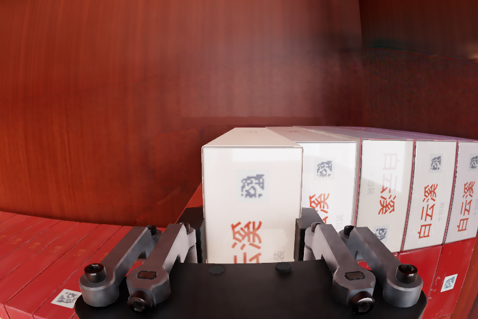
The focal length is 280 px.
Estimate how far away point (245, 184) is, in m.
0.123
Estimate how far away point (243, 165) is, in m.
0.122
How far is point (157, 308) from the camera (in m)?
0.059
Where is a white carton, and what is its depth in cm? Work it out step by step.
Pixel: (263, 187)
Edges: (202, 195), (302, 195)
Span in the image = 302 - 202 = 100 px
Actual span ≈ 4.5 cm
Depth = focal length · actual span / span in the image = 280 · 4.5 / 100 = 12.6 cm
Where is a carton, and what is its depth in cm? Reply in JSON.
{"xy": [429, 196], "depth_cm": 18.8}
